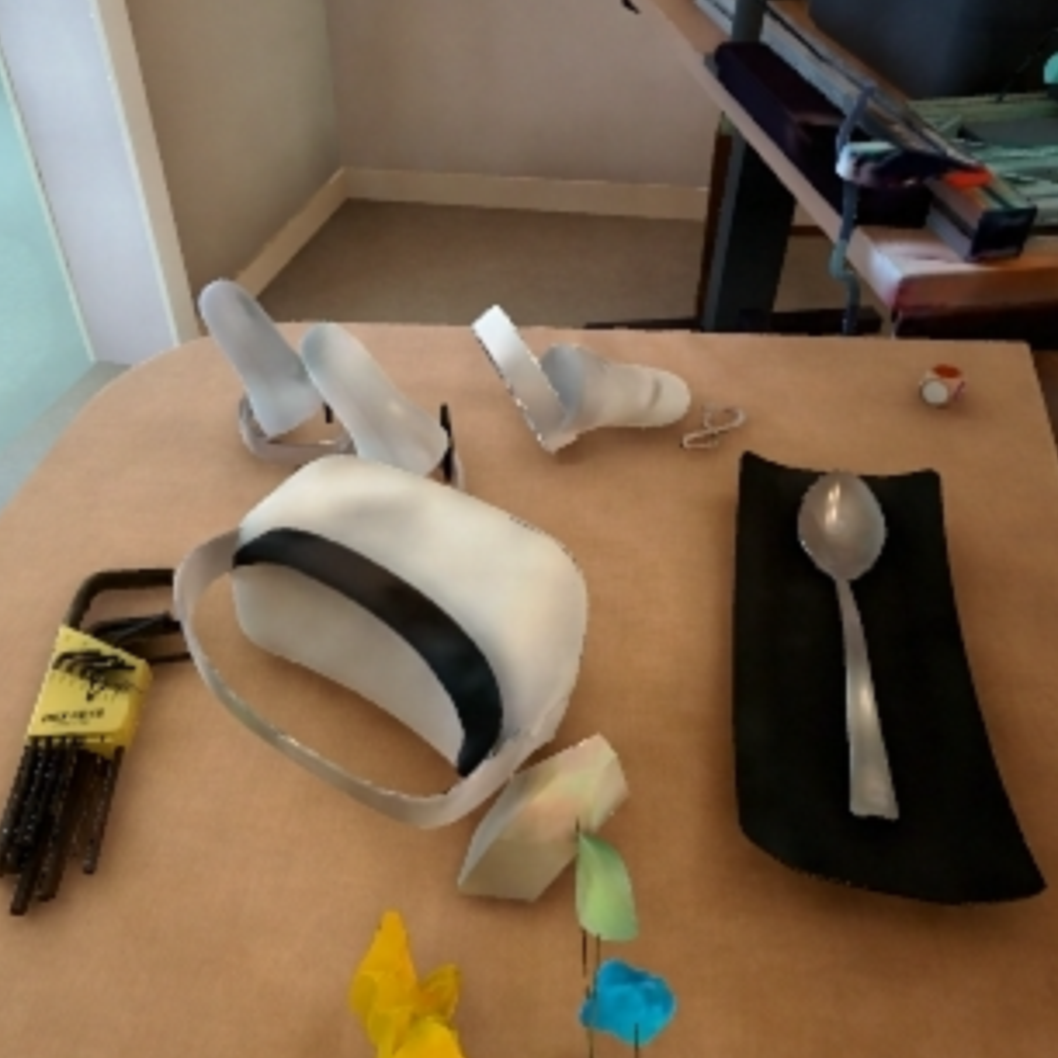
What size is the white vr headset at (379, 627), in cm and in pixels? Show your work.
True size: about 17.8 cm
Endpoints: (213, 537), (558, 725)
Size in the image = sqrt((558 - 213)^2 + (725 - 537)^2) = 393 px
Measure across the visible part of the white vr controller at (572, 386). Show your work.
True size: about 6.5 cm
Endpoints: (548, 450), (588, 347)
Size in the image = sqrt((588 - 548)^2 + (450 - 347)^2) = 110 px
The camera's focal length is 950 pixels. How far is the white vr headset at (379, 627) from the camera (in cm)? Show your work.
Distance from the camera = focal length * true size / size in the image = 950 * 17.8 / 393 = 43.0 cm
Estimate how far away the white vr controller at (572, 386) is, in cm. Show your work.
Distance from the camera = focal length * true size / size in the image = 950 * 6.5 / 110 = 56.1 cm
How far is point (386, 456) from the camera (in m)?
0.52
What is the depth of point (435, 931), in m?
0.37
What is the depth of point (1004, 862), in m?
0.35
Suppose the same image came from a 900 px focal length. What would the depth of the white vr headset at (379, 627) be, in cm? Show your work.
Distance from the camera = focal length * true size / size in the image = 900 * 17.8 / 393 = 40.8 cm
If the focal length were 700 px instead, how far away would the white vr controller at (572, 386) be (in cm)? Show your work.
Distance from the camera = focal length * true size / size in the image = 700 * 6.5 / 110 = 41.4 cm
